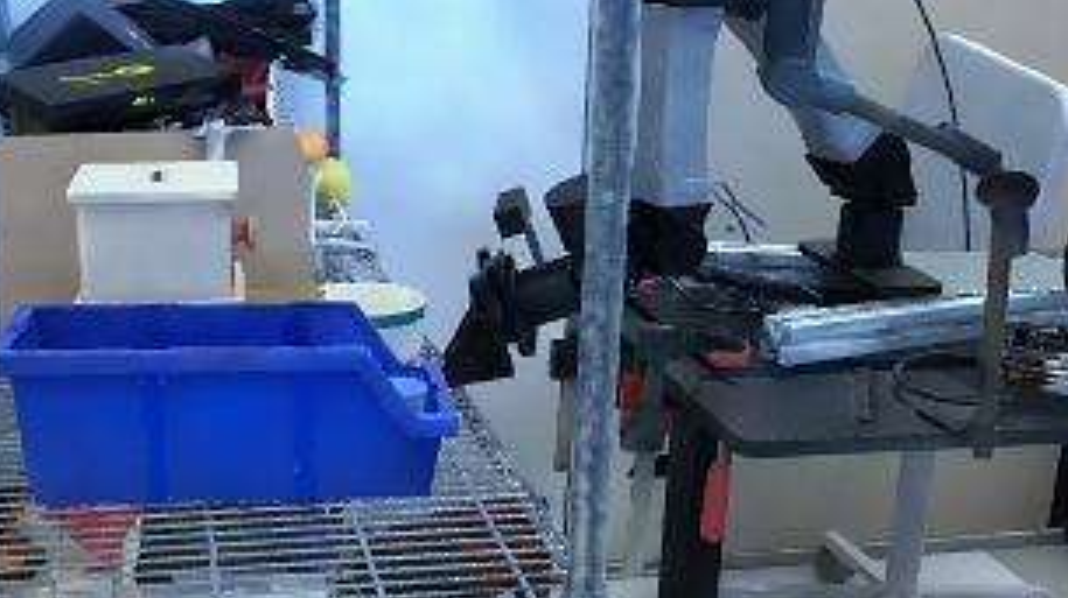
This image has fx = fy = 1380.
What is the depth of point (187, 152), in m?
1.608
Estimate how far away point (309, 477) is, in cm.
110.0
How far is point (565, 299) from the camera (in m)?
1.288
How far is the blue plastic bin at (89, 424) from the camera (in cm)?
109.3
